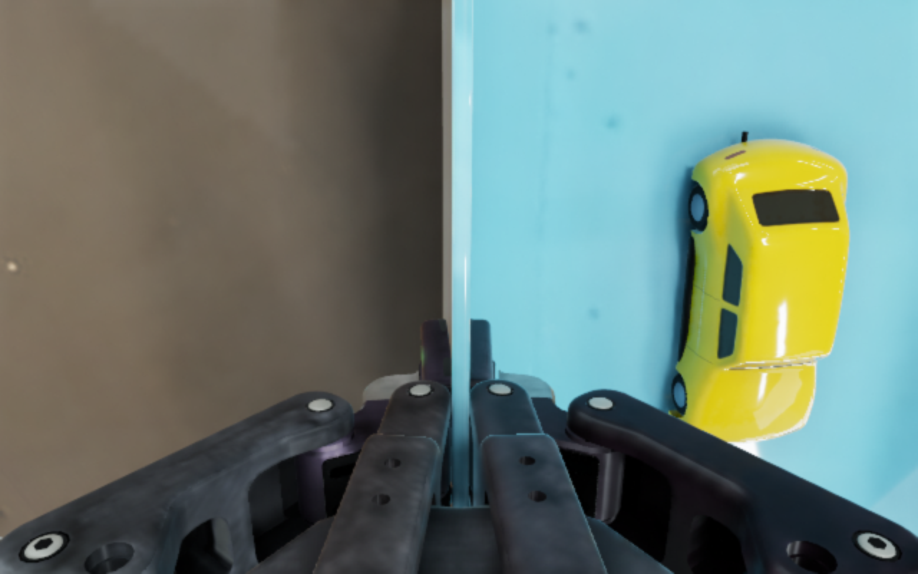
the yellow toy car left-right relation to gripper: Right.
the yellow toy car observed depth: 21cm.
